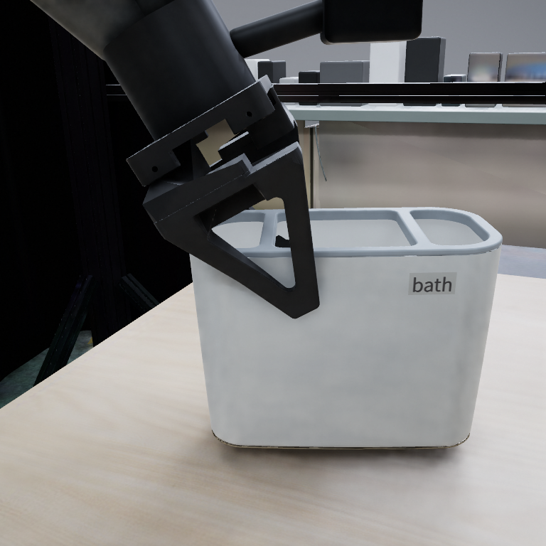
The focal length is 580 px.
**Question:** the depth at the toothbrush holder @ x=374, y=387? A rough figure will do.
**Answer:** 0.29 m.

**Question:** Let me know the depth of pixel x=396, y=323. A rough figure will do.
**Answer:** 0.28 m.

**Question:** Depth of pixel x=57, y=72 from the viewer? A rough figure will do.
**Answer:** 1.36 m.

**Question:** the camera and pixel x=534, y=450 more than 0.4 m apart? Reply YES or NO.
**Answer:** NO.

